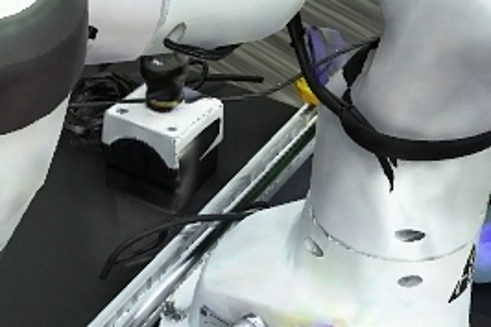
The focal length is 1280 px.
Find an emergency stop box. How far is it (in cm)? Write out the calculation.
Position in the image: (179, 157)
Edge pixels: (111, 107), (217, 149)
Size in the image = √((217 − 111)² + (149 − 107)²) = 114 px
Actual size ≈ 9.9 cm
Depth = focal length × actual size / size in the image = 1280 × 9.9 / 114 = 111.2 cm
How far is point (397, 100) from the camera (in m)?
0.684
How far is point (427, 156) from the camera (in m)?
0.704
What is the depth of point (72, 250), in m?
1.034
